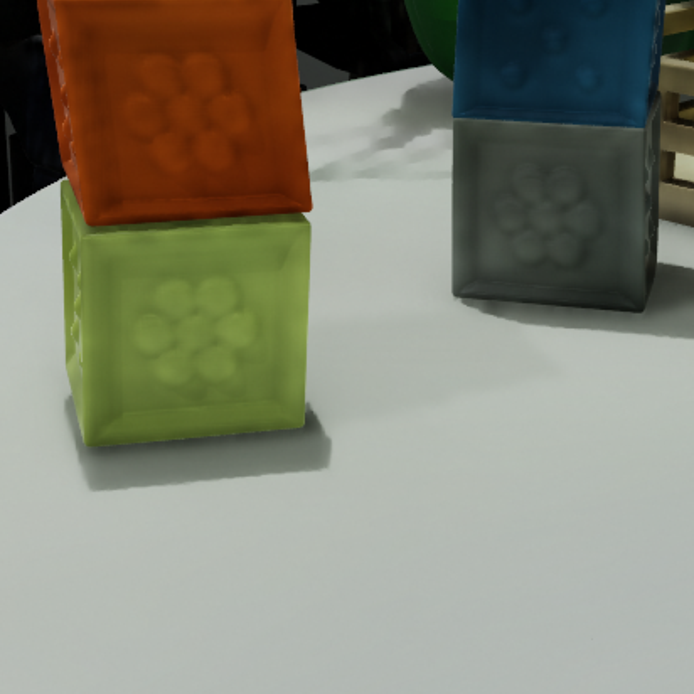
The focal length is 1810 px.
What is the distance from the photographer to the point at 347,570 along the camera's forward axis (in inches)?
14.81

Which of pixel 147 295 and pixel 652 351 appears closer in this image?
pixel 147 295

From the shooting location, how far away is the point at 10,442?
0.436 m

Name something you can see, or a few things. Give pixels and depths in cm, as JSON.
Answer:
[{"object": "orange block", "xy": [223, 112], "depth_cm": 41.5}, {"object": "gray block", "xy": [573, 196], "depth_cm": 52.2}]

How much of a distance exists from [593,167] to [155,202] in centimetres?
15.3

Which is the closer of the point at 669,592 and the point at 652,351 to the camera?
the point at 669,592

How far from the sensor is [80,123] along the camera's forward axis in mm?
407

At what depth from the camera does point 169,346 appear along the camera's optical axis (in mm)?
429

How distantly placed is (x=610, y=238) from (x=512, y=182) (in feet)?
0.106

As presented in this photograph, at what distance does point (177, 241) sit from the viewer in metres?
0.420

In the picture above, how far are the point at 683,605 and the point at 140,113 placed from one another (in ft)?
0.530

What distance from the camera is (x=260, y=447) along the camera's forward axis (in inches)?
17.14

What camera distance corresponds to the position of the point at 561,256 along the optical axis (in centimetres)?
52.9

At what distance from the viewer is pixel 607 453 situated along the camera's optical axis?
43.4cm

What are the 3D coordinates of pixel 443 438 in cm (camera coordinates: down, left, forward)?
(2.2, -2.4, 44.2)

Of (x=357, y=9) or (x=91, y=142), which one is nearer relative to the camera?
(x=91, y=142)

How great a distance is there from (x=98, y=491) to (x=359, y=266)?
178 millimetres

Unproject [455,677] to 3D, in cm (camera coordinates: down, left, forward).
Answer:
(6.2, -2.0, 33.6)
